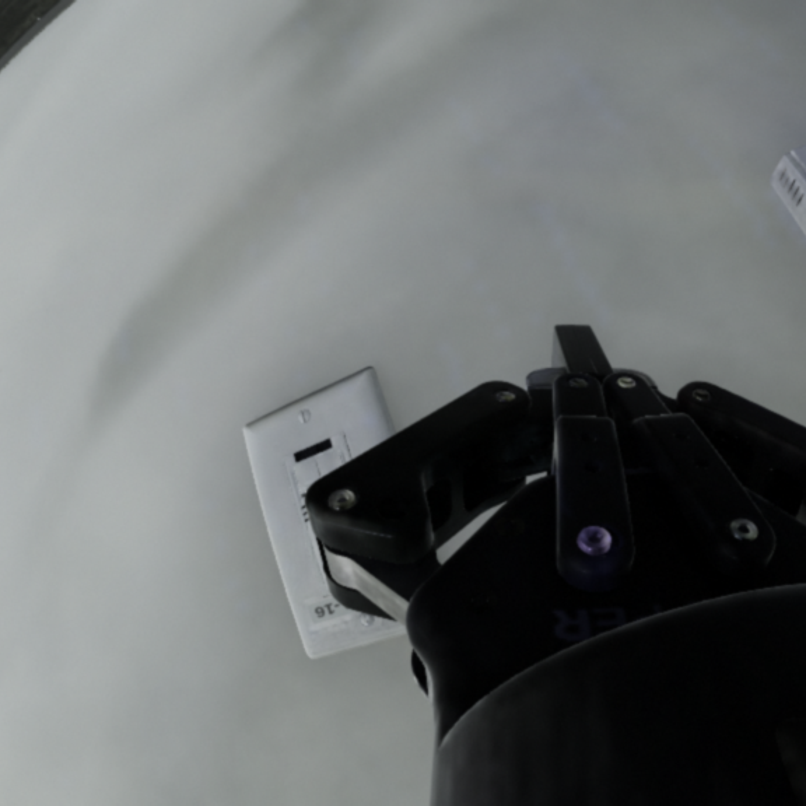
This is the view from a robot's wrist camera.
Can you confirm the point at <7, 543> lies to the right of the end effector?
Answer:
No
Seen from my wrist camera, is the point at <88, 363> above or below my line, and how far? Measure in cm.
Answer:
5.8cm down
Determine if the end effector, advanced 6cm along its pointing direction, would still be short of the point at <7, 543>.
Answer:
No
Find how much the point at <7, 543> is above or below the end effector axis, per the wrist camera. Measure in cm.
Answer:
16.6cm down
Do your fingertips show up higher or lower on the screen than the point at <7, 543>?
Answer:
Higher
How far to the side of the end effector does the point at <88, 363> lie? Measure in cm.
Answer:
29.1cm to the left
